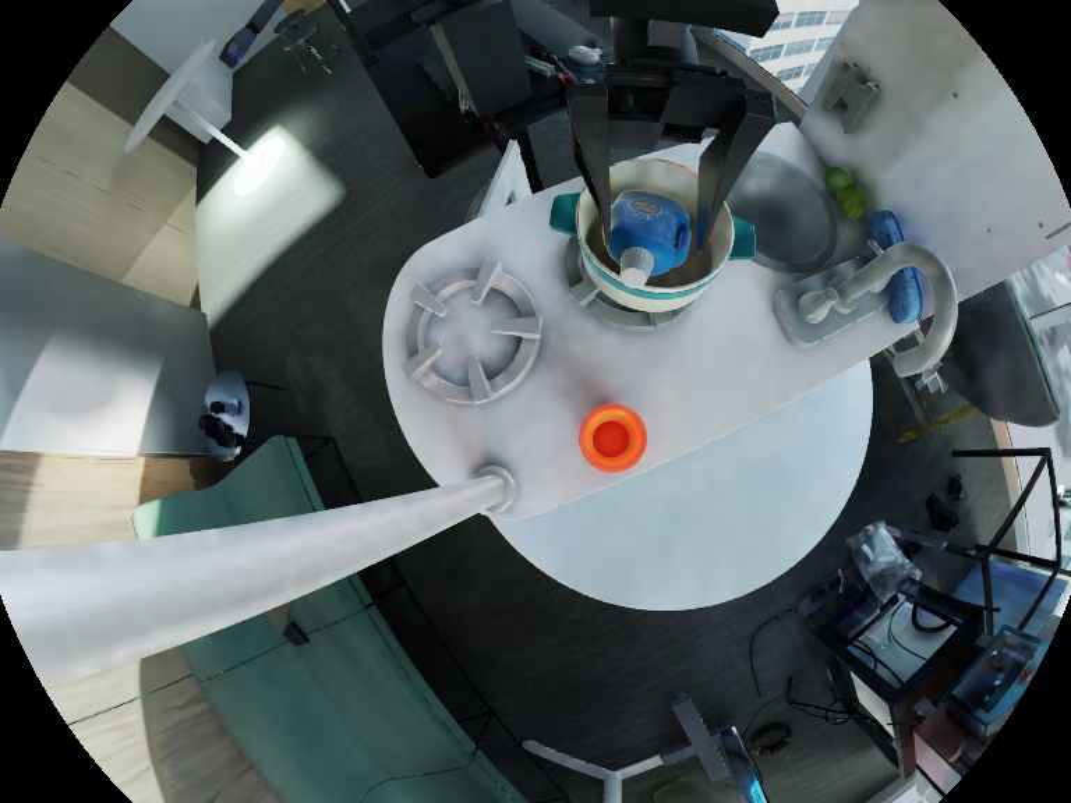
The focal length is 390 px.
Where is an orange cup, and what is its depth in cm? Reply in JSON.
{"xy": [600, 442], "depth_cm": 33.7}
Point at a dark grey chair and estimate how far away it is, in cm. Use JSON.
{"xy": [969, 365], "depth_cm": 72.0}
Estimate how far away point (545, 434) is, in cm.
34.8
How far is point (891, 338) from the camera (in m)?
0.297
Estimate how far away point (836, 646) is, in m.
0.964
